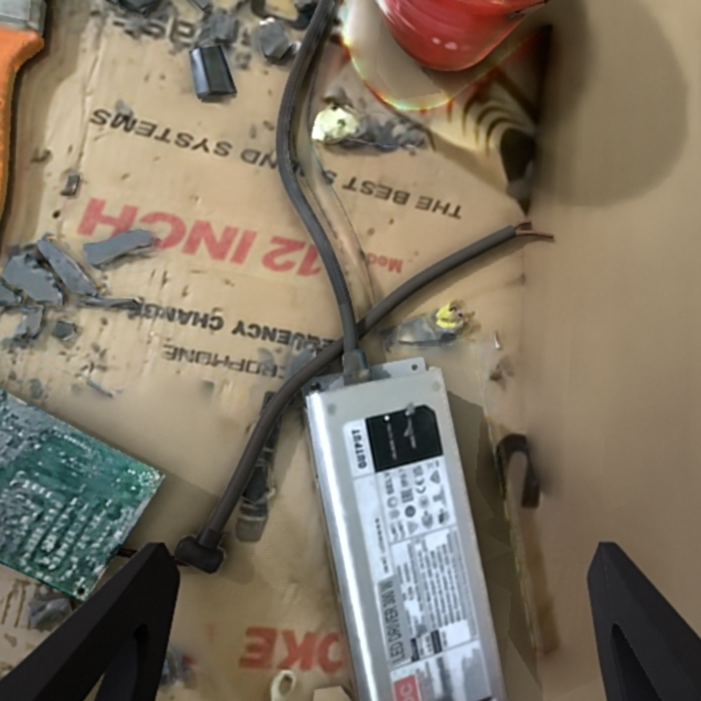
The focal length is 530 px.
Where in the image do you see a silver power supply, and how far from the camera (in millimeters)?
[443,695], 272 millimeters

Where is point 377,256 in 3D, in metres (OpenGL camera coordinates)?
(0.019, 0.060, -0.352)

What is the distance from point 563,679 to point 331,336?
264mm

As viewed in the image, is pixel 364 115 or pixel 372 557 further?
pixel 364 115

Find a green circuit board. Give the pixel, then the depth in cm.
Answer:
[63, 513], 27.8 cm

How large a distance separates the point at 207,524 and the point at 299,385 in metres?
0.091

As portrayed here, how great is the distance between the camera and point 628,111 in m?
0.396

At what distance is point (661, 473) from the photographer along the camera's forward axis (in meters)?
0.347

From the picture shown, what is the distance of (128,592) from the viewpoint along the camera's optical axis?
98 mm

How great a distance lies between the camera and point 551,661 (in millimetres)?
315

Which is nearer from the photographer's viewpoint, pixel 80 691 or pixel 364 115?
pixel 80 691

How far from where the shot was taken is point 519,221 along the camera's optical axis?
36.1 centimetres

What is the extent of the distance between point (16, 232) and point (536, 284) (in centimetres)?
31.7

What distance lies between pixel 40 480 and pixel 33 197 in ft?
0.533

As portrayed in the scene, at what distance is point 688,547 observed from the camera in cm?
33.9

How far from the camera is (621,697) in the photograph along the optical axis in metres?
0.089

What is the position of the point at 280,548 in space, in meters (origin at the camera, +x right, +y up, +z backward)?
(-0.040, -0.117, -0.312)

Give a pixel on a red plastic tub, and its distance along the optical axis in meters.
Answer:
(452,39), 0.336 meters

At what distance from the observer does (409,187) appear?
14.31 inches

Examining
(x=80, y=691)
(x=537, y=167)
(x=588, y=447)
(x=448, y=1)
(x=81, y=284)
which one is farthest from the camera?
(x=537, y=167)
